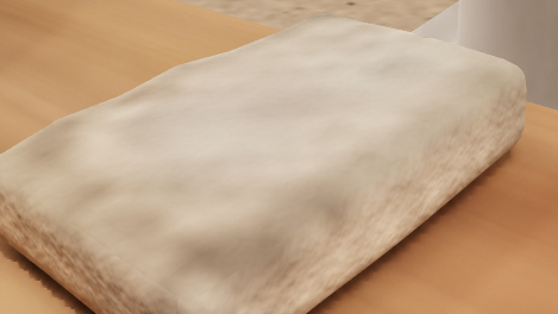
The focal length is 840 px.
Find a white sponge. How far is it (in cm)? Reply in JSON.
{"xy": [221, 171], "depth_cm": 15.9}
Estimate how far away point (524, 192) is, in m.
0.184
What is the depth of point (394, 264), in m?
0.166
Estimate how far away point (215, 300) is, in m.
0.130
